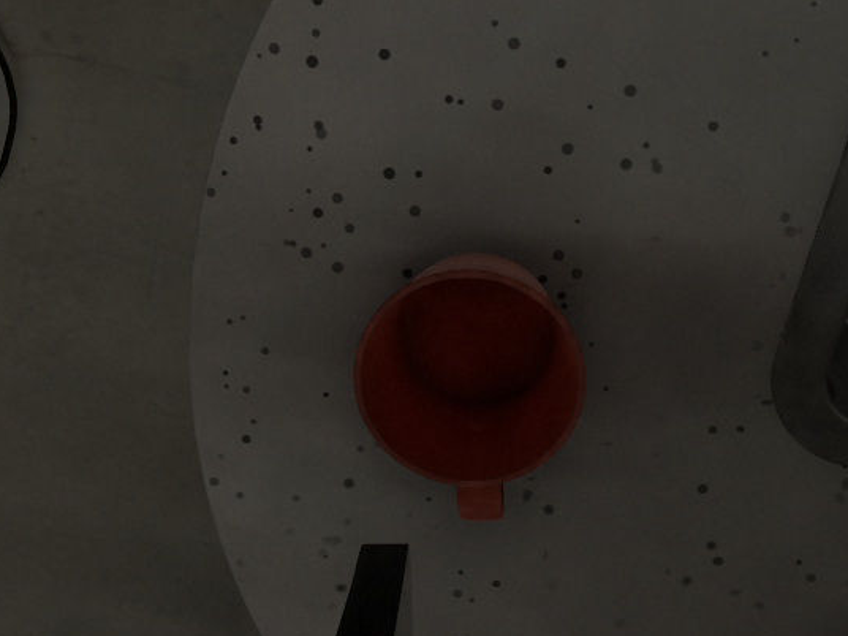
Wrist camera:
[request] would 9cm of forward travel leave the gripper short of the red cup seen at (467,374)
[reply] Yes.
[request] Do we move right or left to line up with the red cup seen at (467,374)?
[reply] left
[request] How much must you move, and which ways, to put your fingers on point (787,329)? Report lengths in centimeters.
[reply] 5.8 to the right / 0.5 up / 13.0 forward
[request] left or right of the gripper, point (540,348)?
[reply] left
